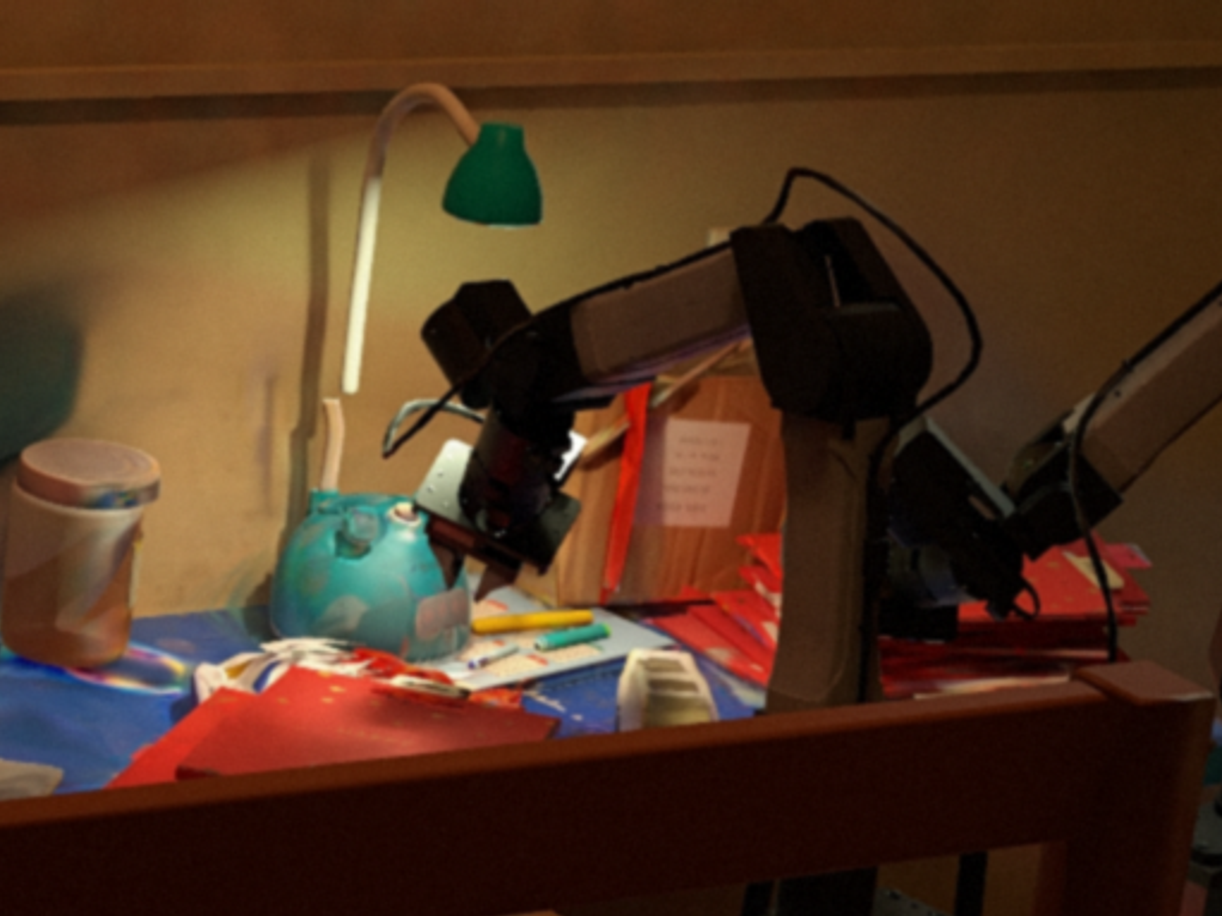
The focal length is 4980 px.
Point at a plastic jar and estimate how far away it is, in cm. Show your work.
Location: (65, 611)
Opposite edges: (61, 667), (76, 509)
Size in pixels = sqrt((76 - 61)^2 + (667 - 509)^2) = 159 px
Physical size: about 11.7 cm
Depth = focal length * physical size / size in pixels = 4980 * 11.7 / 159 = 366.5 cm
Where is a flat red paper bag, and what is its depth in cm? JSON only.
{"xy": [711, 644], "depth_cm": 374.0}
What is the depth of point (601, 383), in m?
3.22
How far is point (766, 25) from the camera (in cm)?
382.7
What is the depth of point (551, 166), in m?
3.74
